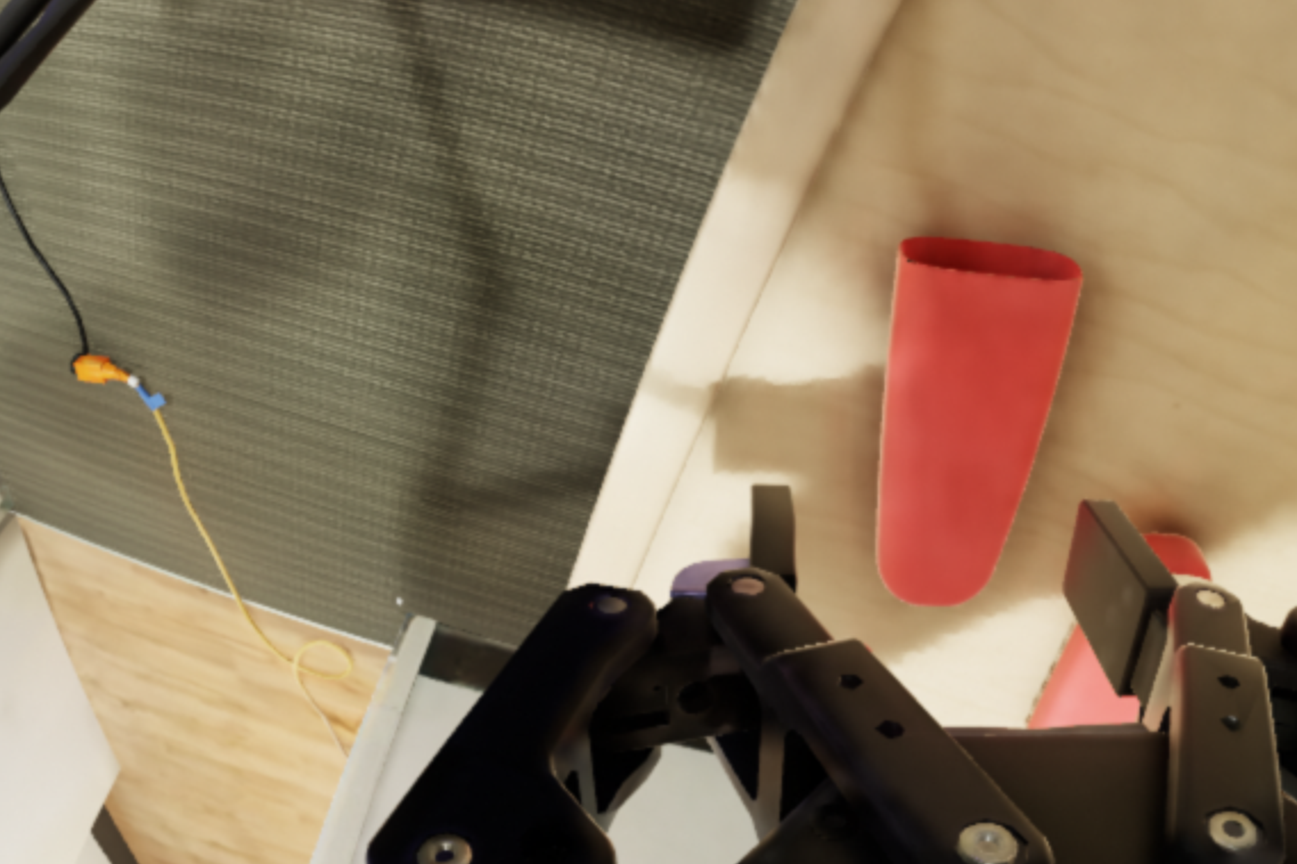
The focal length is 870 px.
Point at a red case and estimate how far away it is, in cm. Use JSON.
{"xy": [976, 318], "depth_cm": 18.4}
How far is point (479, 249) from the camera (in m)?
0.905
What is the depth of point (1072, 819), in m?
0.084
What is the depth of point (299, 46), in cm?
73.9
